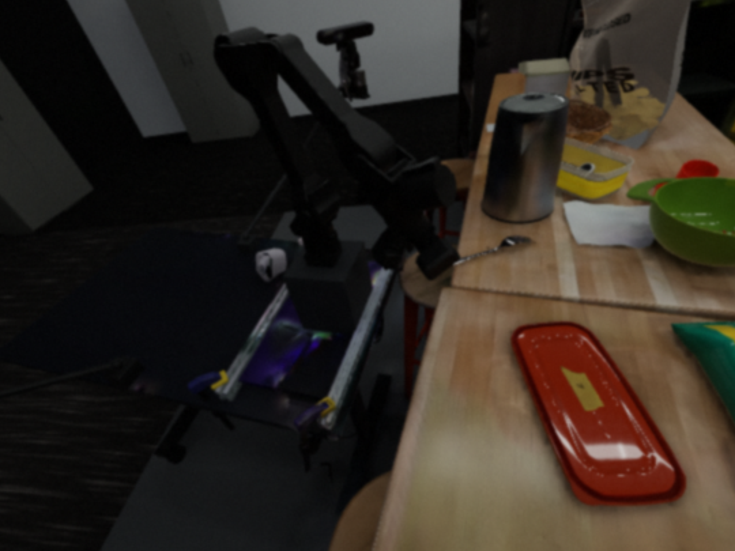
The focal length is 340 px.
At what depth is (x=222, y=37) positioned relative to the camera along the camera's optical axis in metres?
0.496

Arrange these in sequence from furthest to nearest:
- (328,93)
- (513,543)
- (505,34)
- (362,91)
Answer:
(505,34), (362,91), (328,93), (513,543)

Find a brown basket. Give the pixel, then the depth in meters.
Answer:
(581, 124), 0.976 meters

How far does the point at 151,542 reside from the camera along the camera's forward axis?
1207 millimetres

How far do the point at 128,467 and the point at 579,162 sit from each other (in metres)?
1.989

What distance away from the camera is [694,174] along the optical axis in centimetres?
76.1

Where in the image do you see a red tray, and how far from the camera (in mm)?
(591, 395), 421 mm

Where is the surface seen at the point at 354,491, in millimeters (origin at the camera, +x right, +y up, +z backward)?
(-44, -744, -1150)

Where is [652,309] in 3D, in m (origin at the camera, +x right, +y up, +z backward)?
(0.440, -0.053, -0.532)

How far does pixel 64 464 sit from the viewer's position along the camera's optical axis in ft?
4.891

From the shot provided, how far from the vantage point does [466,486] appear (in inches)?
14.79

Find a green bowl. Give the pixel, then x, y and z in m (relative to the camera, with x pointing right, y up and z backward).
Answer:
(681,212), at (0.577, 0.114, -0.642)

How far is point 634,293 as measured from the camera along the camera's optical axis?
552mm

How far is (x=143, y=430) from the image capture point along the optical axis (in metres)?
1.566

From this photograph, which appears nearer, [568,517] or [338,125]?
[568,517]

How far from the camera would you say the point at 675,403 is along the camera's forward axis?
1.357 ft

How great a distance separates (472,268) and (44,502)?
6.399 feet

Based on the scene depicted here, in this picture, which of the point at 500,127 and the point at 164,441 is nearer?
the point at 500,127

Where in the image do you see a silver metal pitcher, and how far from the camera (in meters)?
(538,117), 0.616 meters

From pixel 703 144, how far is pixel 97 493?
236.3 cm

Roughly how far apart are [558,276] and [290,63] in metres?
0.541
